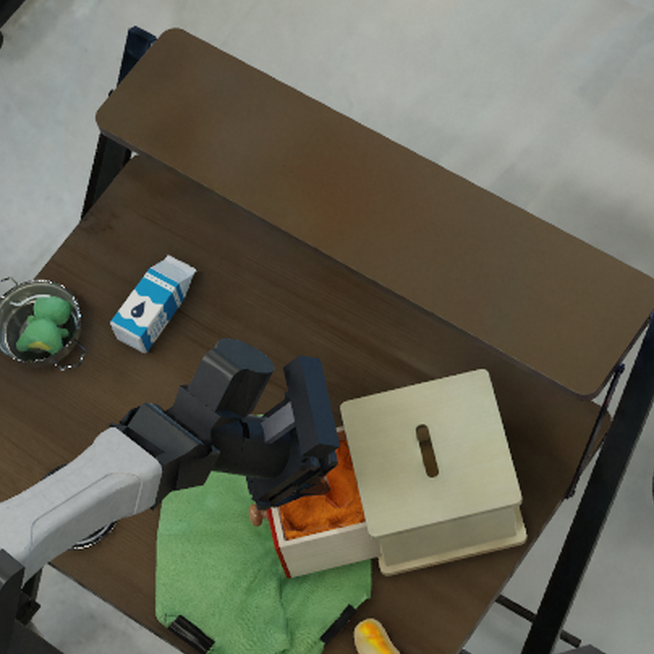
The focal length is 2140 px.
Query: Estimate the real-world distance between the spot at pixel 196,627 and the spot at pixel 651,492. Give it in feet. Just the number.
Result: 3.1
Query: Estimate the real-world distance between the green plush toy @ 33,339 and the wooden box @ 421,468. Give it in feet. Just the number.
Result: 1.6
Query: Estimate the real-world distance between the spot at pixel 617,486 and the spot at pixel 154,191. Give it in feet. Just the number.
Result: 2.0
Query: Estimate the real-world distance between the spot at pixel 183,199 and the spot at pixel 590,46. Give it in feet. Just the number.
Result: 3.5
